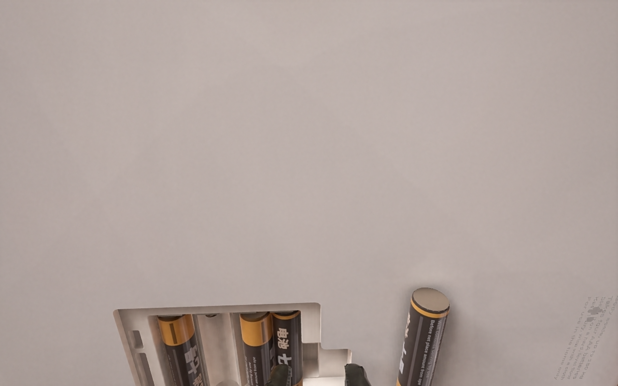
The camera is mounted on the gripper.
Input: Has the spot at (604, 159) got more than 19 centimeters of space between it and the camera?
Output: No
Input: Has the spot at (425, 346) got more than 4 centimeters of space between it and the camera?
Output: Yes
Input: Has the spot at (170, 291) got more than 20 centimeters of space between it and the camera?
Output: No
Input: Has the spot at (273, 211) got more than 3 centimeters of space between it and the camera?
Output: Yes
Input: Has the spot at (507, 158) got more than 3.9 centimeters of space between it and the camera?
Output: Yes
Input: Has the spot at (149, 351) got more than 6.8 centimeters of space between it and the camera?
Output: Yes
